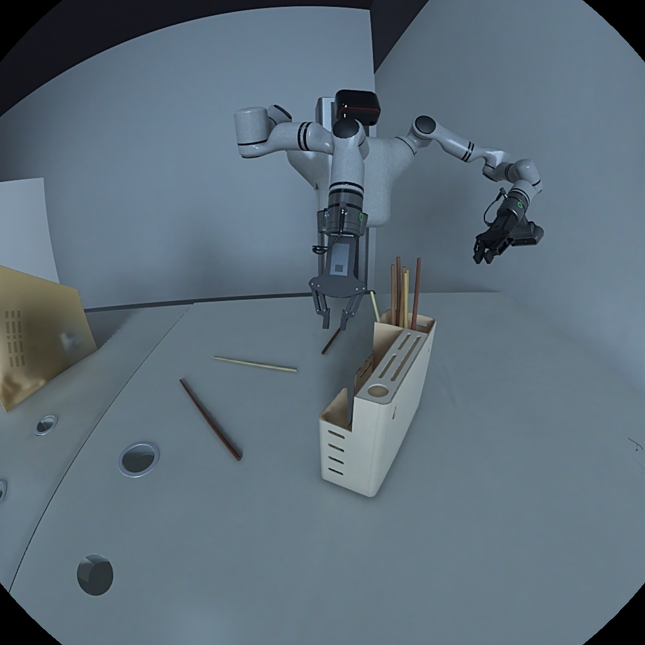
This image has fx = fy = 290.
Q: What is the distance between the camera and the surface at (331, 118)?
A: Approx. 757mm.
Q: The surface at (383, 471) — depth?
A: Approx. 299mm.
Q: Is the separation between the cream utensil holder at (383, 414) and the camera under 100mm?
A: No.
Q: Estimate the distance from the camera to the surface at (371, 366).
A: Approx. 405mm.
Q: How far back is the surface at (50, 370) relative to the surface at (11, 346), as seen by the camera?
A: Approx. 113mm.
Q: How far does the camera sit from the surface at (14, 335)?
A: Approx. 376mm.
Q: please estimate depth for the surface at (264, 365)
A: Approx. 574mm.
Q: Estimate the real-world distance between the cream utensil holder at (383, 414) and the surface at (331, 118).
A: Approx. 901mm.
